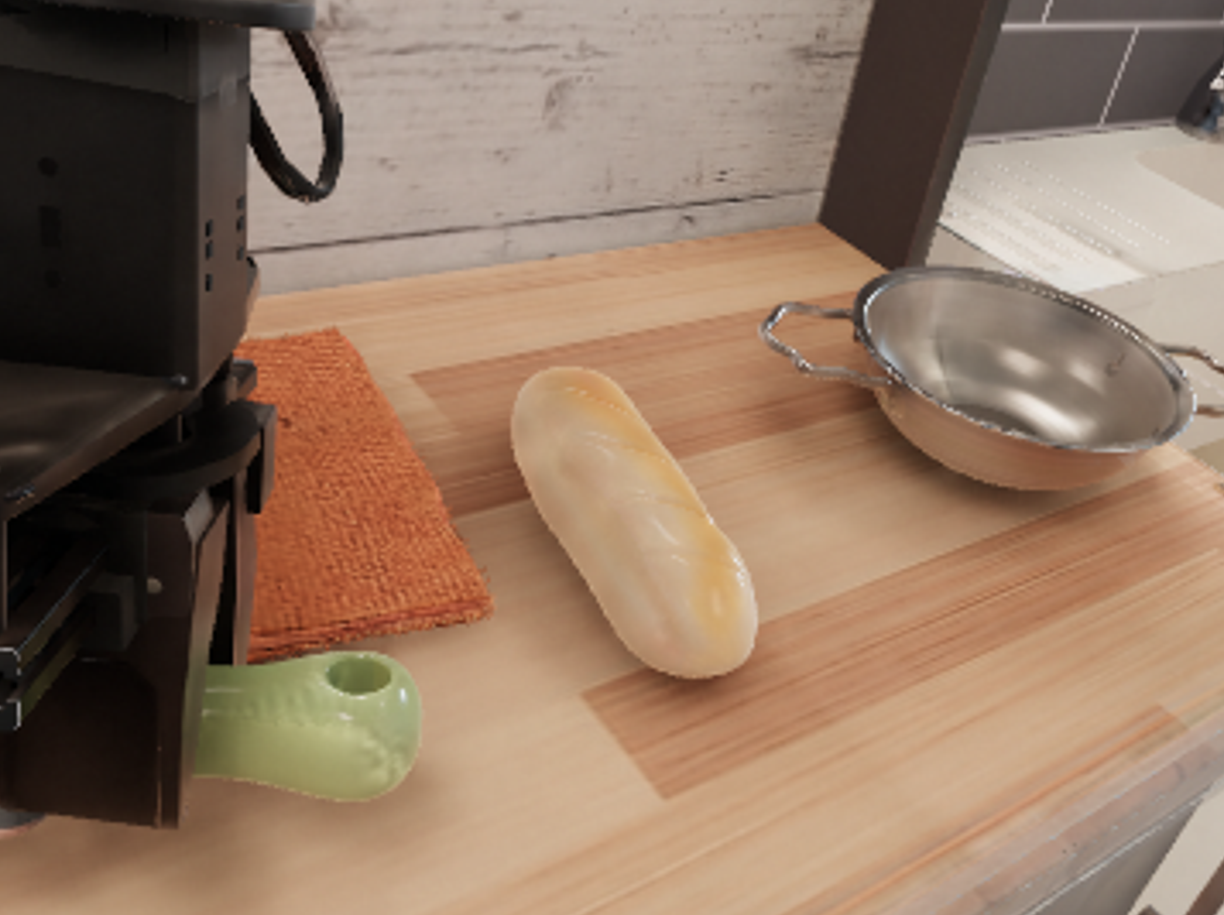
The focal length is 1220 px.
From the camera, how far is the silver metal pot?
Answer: Approx. 377 mm.
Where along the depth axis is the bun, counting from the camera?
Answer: Approx. 246 mm.
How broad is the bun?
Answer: Approx. 30 mm.
